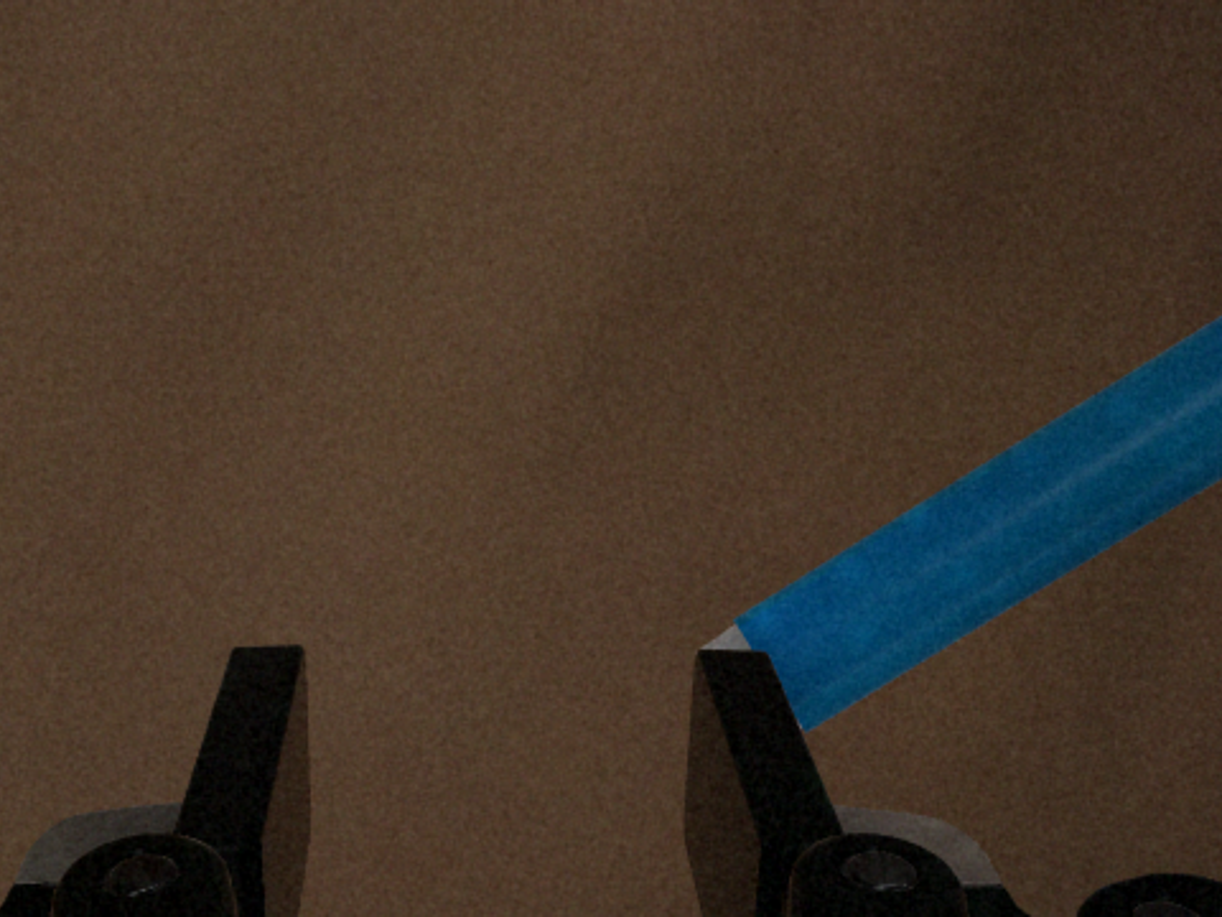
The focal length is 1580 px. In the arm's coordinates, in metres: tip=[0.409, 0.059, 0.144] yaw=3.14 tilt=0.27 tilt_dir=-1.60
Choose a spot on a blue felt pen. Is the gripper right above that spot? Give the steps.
Blue felt pen: pixel (1004, 543)
Spot straight below the gripper: (474, 541)
Offset right in the picture ~ 0.055 m
Offset up in the picture ~ 0.017 m
Picture right, in the arm's axes = (cos(yaw), sin(yaw)) = (cos(3.14), sin(3.14)) = (-1.000, 0.002)
Picture up, in the arm's axes = (-sin(yaw), cos(yaw)) = (-0.002, -1.000)
Move = offset right * picture right + offset up * picture up = 0.055 * (-1.000, 0.002) + 0.017 * (-0.002, -1.000) = (-0.055, -0.017) m
New position = tip + move = (0.409, 0.059) + (-0.055, -0.017) = (0.354, 0.042) m
Distance to move = sqrt((-0.055)**2 + (-0.017)**2) = 0.058 m
Lined up (within 0.02 m)? 0.058 >= 0.02, so no
